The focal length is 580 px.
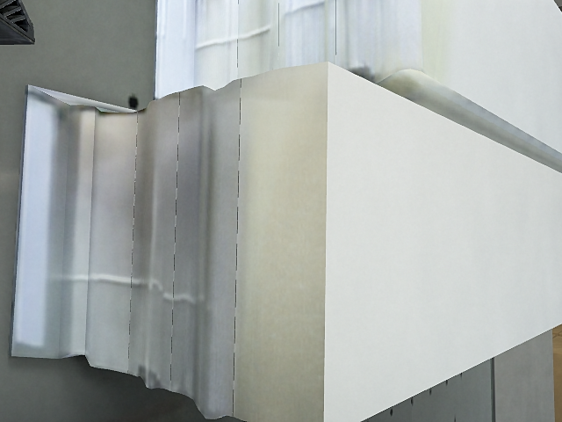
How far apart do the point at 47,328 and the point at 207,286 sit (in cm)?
8.2

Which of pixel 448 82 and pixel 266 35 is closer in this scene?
pixel 448 82

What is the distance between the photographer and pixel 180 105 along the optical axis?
20.1 cm

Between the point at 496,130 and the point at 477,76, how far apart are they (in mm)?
69

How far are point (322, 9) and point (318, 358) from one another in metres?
0.14

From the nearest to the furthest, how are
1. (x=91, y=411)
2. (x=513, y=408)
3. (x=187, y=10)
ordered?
(x=91, y=411) → (x=187, y=10) → (x=513, y=408)

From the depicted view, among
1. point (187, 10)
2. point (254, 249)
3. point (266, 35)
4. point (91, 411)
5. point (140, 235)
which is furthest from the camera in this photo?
point (187, 10)

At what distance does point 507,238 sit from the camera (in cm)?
29.9

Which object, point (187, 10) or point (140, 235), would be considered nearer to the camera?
point (140, 235)

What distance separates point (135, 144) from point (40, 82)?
0.04m

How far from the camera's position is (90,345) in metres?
0.23

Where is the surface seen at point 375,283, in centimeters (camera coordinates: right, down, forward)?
(2.9, 2.2, 18.1)

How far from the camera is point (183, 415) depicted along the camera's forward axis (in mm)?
283

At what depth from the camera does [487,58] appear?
0.27 metres

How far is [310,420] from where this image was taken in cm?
15.7

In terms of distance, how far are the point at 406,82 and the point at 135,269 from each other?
0.12 m

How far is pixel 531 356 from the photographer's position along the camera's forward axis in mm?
829

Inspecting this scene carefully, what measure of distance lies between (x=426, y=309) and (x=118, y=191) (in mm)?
124

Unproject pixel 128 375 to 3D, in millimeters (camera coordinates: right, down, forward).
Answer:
(-67, 73, 257)

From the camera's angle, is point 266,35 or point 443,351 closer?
point 443,351

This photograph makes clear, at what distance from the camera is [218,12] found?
289 mm

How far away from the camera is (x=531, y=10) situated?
346mm

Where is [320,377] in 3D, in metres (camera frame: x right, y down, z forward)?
(0.011, 0.044, 0.156)
